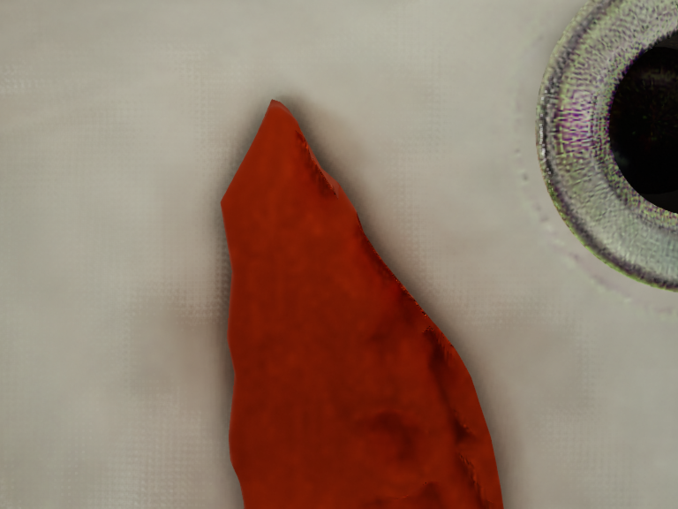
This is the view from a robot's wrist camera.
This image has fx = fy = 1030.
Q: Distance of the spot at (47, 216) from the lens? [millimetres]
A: It's 204 mm away.
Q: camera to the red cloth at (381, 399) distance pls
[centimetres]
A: 18.5 cm, roughly.
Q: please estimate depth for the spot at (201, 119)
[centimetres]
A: Roughly 20.3 cm.
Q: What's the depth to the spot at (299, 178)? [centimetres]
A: The spot at (299, 178) sits about 18.5 cm away.
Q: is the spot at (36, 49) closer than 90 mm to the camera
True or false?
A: false
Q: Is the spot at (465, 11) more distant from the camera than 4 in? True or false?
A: true
